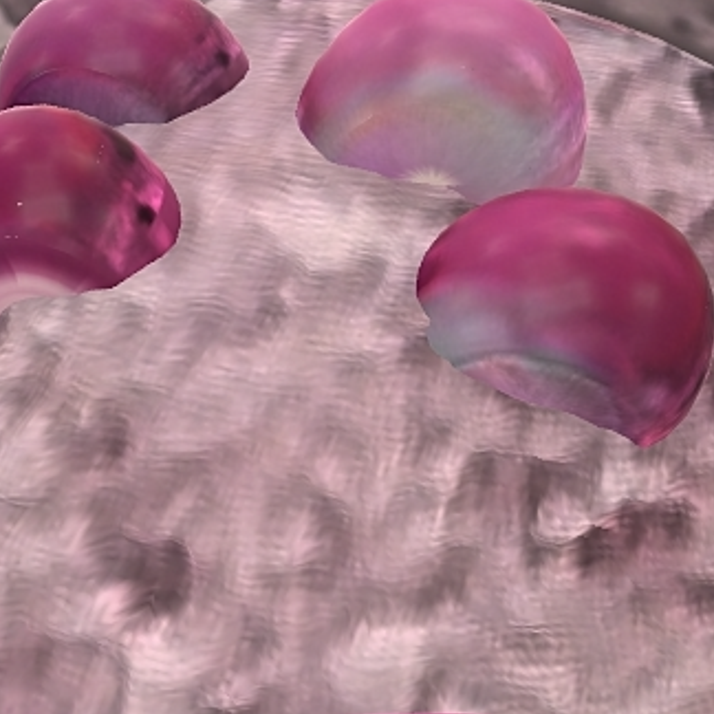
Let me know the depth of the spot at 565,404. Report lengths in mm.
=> 126 mm, roughly.
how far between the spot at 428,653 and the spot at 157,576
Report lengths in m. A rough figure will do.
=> About 0.04 m.
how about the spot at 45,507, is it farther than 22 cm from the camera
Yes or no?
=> no
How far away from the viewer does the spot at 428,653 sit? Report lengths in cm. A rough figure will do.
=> Estimated at 11 cm.
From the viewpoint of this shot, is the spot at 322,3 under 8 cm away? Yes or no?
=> no
